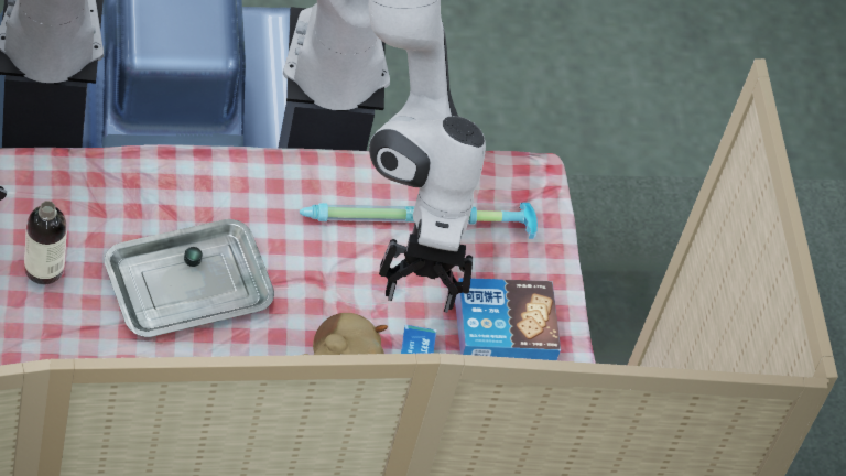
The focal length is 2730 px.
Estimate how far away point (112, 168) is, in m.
4.610
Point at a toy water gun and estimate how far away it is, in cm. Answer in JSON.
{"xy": [329, 213], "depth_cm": 459.4}
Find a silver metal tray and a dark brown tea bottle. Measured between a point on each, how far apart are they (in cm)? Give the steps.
Silver metal tray: pixel (144, 292), depth ≈ 448.1 cm
Dark brown tea bottle: pixel (47, 240), depth ≈ 435.1 cm
Difference across the image ≈ 16.5 cm
Depth difference = 448.1 − 435.1 = 13.0 cm
Straight-line distance = √(difference across the image² + depth difference²) = √(16.5² + 13.0²) = 21.0 cm
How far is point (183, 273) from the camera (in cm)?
451.3
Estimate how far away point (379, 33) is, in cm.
417.7
